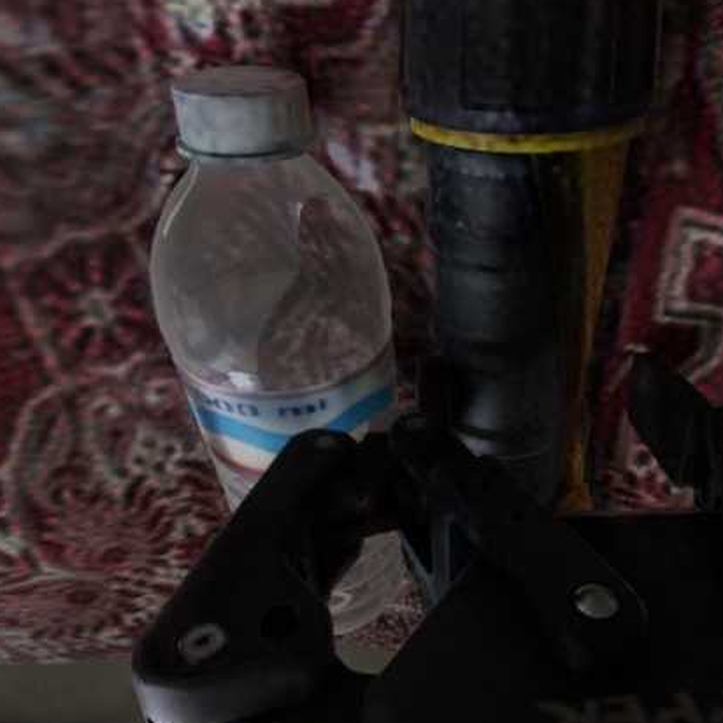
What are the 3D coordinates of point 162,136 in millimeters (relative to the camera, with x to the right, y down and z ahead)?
(-52, -62, 170)

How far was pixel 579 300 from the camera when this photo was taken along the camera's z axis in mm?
136

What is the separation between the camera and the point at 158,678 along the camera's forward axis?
0.238 ft

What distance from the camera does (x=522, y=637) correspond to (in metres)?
0.07

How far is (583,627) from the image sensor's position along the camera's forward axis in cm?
6.5

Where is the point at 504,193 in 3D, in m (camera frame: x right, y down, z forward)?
(0.031, -0.035, 0.119)

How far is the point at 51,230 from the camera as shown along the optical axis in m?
0.17

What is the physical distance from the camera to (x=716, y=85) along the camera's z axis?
12.2cm

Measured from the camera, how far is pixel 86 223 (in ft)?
0.56

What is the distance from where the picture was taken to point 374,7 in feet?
0.43

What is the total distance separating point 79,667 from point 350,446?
1.102ft

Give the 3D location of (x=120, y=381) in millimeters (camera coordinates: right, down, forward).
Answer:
(-72, 6, 196)

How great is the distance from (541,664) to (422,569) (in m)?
0.05

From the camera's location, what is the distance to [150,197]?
176mm
